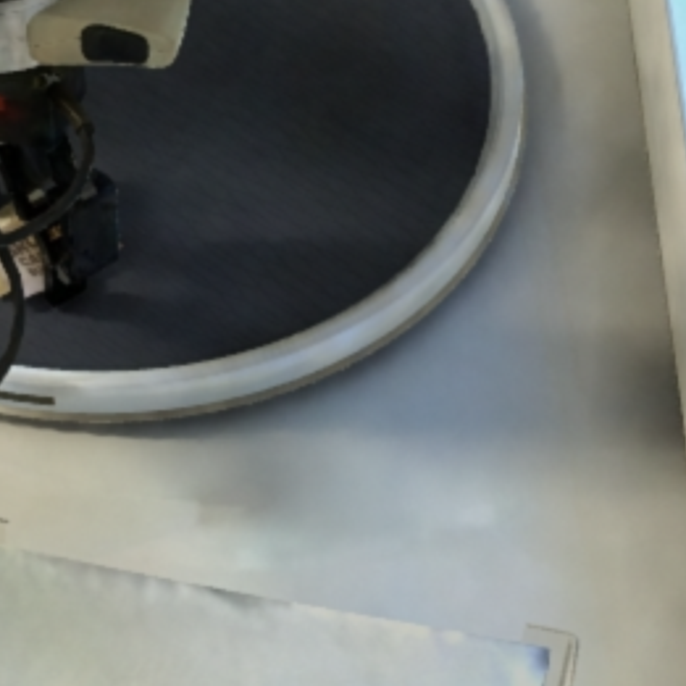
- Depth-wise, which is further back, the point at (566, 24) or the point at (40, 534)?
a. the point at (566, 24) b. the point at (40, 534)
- a. the point at (566, 24)
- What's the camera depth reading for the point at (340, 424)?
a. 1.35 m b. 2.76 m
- a. 1.35 m
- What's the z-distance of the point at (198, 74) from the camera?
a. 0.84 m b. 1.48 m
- b. 1.48 m
